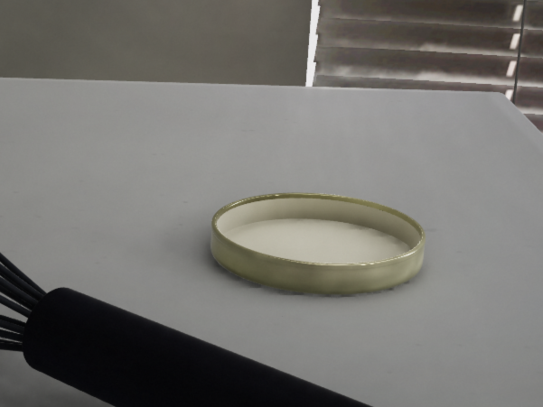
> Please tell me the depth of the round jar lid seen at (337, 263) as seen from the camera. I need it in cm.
46.9 cm.
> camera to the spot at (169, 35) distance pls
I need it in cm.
Estimated at 109.9 cm.
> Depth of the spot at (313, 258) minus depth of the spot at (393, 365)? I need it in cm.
About 6.8 cm further away.
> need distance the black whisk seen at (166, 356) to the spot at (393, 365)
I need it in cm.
8.7 cm or so.
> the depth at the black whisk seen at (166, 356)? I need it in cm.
36.2 cm, roughly.
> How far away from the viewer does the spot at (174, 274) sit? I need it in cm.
It's about 48.0 cm away.
